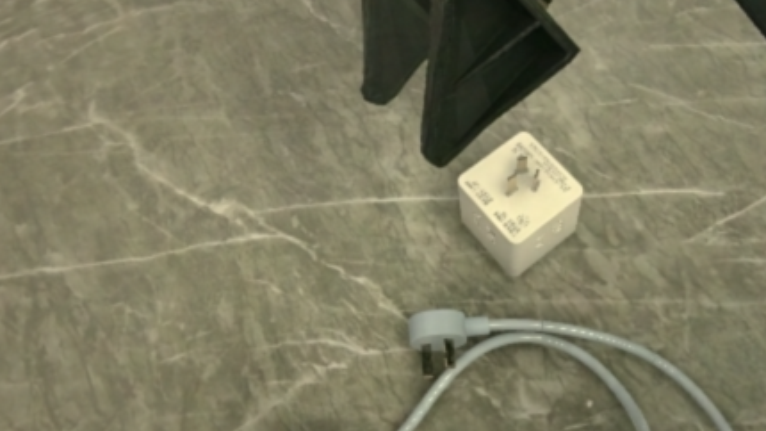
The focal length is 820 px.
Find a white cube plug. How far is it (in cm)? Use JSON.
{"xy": [517, 214], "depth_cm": 51.2}
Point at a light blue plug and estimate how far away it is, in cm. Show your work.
Position in the image: (428, 335)
Opposite edges: (415, 348), (487, 320)
Size in pixels = √((487 − 415)² + (348 − 320)²) = 77 px
Real size ≈ 5.0 cm
Depth = focal length × real size ÷ size in pixels = 820 × 5.0 ÷ 77 = 53.2 cm
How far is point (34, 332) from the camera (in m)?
0.547
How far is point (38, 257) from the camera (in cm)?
57.6
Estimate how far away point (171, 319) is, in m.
0.547
